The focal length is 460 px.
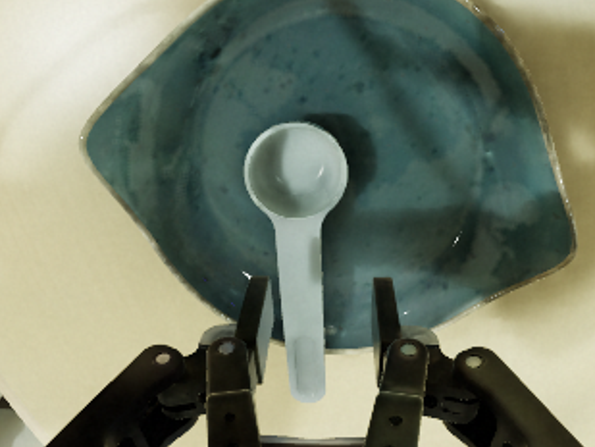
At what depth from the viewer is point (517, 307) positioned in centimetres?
24.9

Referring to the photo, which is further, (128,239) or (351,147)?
(128,239)

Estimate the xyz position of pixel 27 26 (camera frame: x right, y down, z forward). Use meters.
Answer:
(-0.144, -0.101, 0.196)

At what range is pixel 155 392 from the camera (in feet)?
0.381

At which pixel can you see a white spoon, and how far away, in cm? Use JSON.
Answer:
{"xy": [293, 176], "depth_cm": 20.6}

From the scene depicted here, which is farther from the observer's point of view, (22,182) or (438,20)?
(22,182)

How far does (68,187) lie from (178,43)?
11.9 cm

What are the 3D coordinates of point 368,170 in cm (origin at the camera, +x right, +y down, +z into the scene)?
(3.3, -2.4, 20.6)

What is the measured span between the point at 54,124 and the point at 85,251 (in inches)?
3.04

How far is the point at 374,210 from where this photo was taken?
214 millimetres

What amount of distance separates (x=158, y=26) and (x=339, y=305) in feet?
0.547

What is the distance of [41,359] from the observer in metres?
0.300

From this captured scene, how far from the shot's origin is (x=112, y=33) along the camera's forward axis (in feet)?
0.645

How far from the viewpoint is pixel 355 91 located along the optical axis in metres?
0.190

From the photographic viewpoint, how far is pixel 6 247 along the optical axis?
0.844ft

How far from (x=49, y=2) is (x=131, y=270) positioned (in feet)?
0.511

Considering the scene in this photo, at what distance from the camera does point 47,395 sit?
1.049 feet
